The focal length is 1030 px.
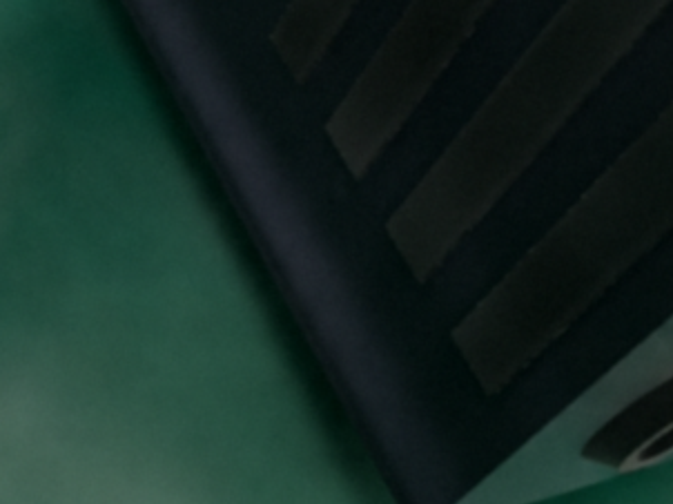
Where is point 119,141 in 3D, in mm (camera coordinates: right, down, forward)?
(-39, -19, 191)

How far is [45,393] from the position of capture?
14.7 cm

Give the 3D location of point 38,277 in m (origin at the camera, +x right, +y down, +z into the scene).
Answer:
(-0.045, 0.004, 0.160)

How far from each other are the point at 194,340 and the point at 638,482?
102mm

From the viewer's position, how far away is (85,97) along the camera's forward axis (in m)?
0.194

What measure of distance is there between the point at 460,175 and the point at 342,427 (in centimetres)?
5.4

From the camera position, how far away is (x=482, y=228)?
14.0 cm

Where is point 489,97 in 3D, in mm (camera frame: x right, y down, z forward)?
(21, -21, 139)

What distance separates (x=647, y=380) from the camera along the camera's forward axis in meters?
0.138

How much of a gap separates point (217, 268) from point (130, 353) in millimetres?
29

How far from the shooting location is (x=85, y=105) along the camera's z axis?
0.632 ft

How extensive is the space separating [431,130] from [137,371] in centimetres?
5.7

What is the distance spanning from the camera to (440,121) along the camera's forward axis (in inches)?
5.73

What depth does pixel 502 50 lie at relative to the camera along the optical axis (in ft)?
0.450

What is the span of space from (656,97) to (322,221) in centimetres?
6.1

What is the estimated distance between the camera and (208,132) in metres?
0.186

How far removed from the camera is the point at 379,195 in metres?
0.154

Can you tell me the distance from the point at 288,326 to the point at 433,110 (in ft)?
0.178
